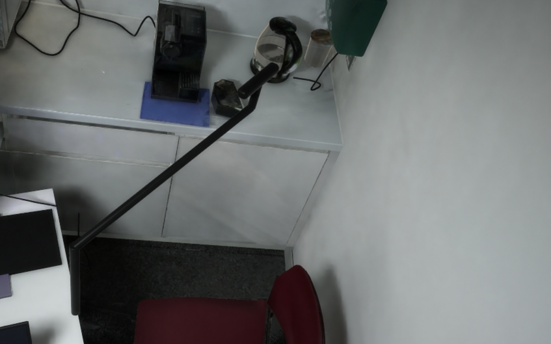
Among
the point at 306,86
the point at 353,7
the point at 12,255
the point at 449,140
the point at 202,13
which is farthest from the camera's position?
the point at 306,86

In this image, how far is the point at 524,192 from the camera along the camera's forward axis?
1246mm

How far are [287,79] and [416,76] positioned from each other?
0.840m

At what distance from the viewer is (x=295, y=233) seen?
113.32 inches

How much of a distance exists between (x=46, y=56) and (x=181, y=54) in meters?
0.513

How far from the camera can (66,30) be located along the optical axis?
2415 mm

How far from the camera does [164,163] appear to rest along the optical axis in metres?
2.444

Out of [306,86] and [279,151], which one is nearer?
[279,151]

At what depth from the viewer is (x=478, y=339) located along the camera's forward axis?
1.355m

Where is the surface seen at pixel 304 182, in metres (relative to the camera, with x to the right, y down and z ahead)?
(0.123, 0.044, 2.564)

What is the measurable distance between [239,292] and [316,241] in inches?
20.72

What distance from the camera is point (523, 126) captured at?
127.2 cm

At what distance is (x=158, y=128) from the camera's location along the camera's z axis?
225.4 centimetres

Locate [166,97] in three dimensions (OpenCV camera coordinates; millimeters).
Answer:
(-404, -279, 2294)

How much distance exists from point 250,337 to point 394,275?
0.669m

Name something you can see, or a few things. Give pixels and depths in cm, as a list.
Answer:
- base door (243, 185): 255.4 cm
- black coffee machine (172, 43): 213.8 cm
- blue cloth (150, 105): 227.2 cm

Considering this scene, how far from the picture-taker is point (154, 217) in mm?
2701

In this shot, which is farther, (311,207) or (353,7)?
(311,207)
